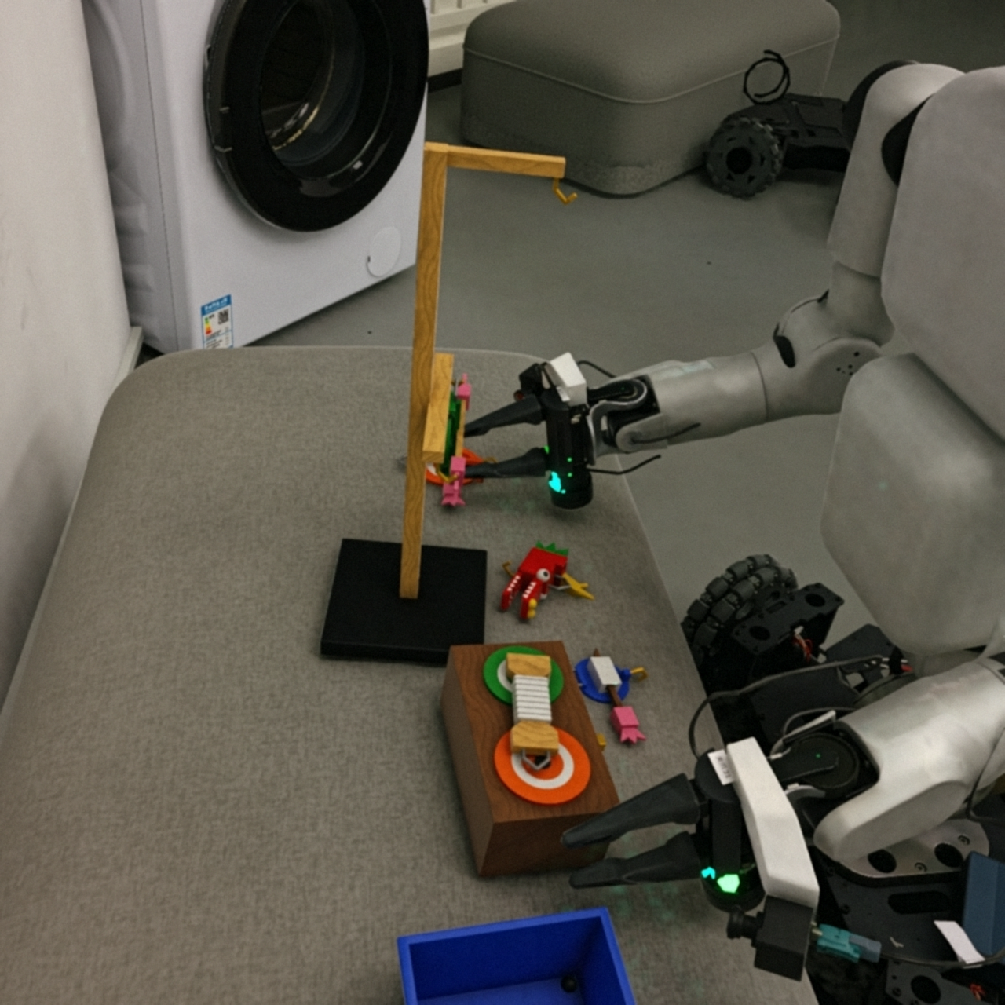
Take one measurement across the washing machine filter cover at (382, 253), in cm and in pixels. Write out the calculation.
Real size: about 10.0 cm
Edge pixels: (372, 275), (395, 229)
Apparent size = sqrt((395 - 372)^2 + (275 - 229)^2) = 51 px
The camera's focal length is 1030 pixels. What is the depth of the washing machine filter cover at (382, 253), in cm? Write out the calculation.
Distance = focal length * real size / apparent size = 1030 * 10.0 / 51 = 202.0 cm
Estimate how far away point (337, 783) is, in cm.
70.7
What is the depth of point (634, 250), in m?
2.34
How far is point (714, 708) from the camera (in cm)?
115.8
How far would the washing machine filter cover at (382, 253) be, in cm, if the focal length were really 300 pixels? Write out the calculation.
Distance = focal length * real size / apparent size = 300 * 10.0 / 51 = 58.8 cm
